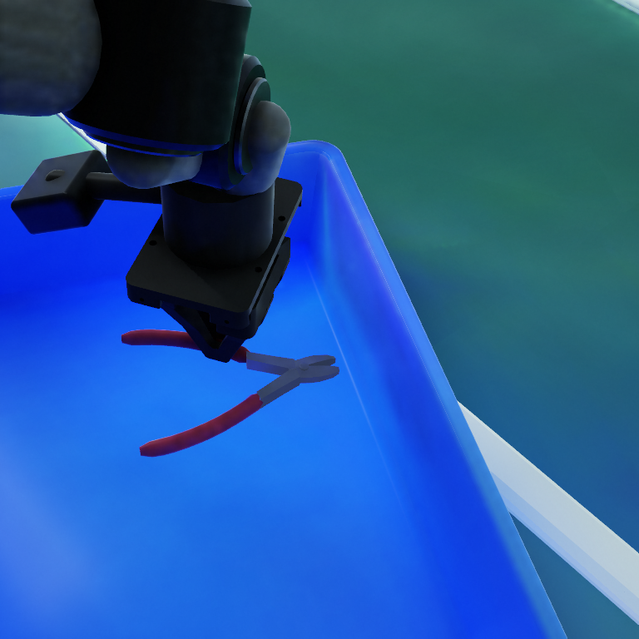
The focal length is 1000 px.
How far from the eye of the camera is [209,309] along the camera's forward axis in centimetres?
49.4

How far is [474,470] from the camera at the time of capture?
1.660 feet

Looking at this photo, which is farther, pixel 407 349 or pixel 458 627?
pixel 407 349

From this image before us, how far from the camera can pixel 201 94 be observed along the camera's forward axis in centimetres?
35.6

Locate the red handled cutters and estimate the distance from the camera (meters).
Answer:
(291, 372), 0.586 meters

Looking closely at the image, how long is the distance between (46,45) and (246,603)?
0.322 metres

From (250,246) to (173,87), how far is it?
0.162 m

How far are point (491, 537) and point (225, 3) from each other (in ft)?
0.929

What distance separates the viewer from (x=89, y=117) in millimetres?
355

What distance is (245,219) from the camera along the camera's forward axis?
1.600 feet

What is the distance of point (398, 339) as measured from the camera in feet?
1.889

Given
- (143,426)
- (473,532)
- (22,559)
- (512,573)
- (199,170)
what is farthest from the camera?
(143,426)

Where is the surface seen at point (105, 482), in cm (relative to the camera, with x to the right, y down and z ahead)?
(-12.4, 9.4, 58.0)

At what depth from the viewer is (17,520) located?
56.2 cm

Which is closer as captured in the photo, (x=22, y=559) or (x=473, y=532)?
(x=473, y=532)

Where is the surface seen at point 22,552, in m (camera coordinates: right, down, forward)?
(-0.162, 0.128, 0.549)

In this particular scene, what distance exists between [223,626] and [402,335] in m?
0.185

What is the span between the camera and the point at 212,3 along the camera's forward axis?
0.345 metres
